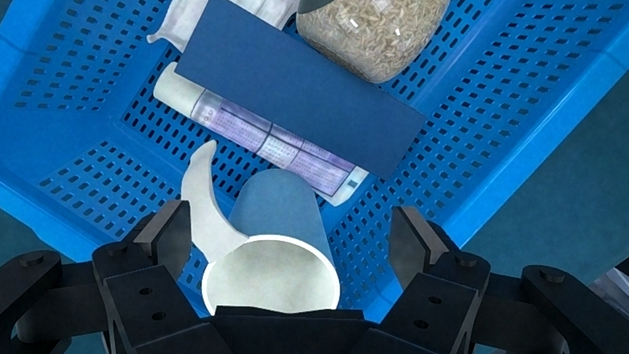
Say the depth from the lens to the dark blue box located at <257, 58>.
261mm
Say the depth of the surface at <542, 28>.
269mm
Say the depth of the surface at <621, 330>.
85mm
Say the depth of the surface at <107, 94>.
292mm
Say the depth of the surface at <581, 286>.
100mm
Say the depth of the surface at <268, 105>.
271mm
